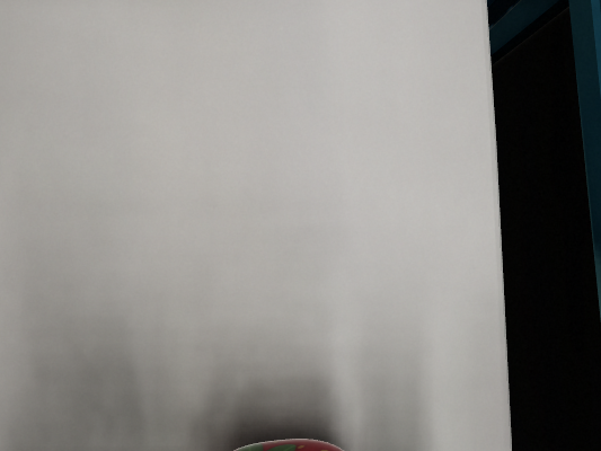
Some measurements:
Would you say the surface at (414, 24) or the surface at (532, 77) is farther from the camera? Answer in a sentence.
The surface at (532, 77) is farther.
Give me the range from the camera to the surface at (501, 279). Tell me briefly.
About 17.7 cm.
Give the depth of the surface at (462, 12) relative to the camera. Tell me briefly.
17.7 cm.
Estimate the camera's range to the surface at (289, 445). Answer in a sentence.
The depth is 15.7 cm.
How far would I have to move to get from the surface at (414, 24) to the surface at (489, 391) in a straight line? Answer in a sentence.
It's about 11.8 cm.
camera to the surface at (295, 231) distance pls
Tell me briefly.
Maybe 17.3 cm.
